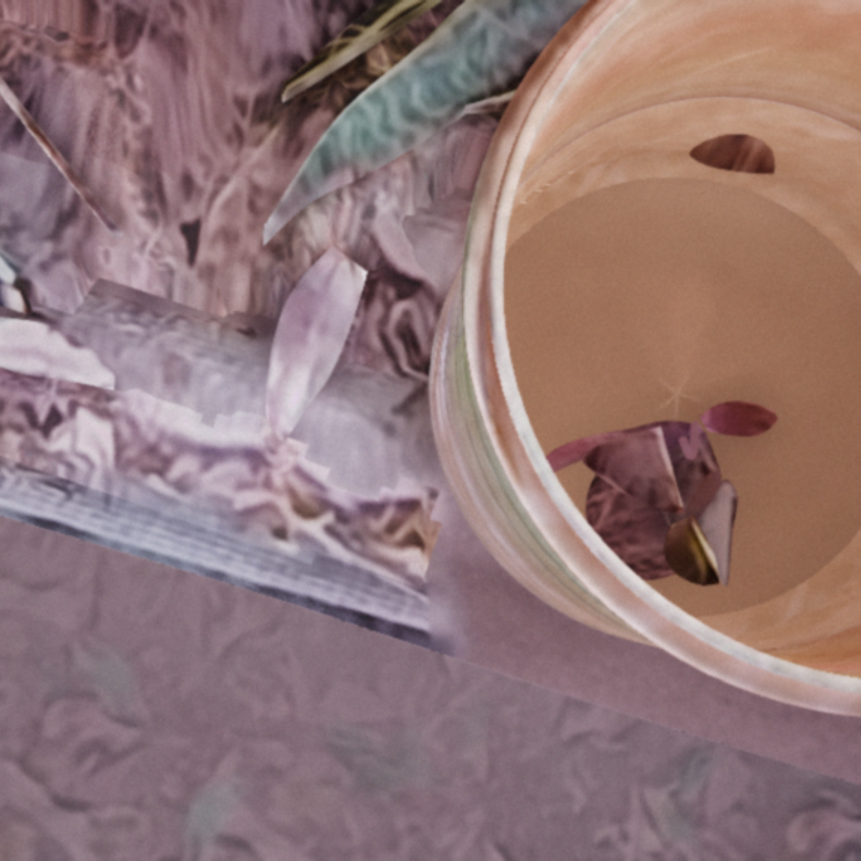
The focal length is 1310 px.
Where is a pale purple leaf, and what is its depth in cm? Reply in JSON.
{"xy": [308, 334], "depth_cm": 47.3}
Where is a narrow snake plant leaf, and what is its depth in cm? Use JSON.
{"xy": [363, 32], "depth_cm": 45.4}
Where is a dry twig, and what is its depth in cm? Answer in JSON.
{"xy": [68, 168], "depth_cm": 46.0}
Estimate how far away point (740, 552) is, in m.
0.462
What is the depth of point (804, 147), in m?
0.440
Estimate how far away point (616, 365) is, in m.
0.470
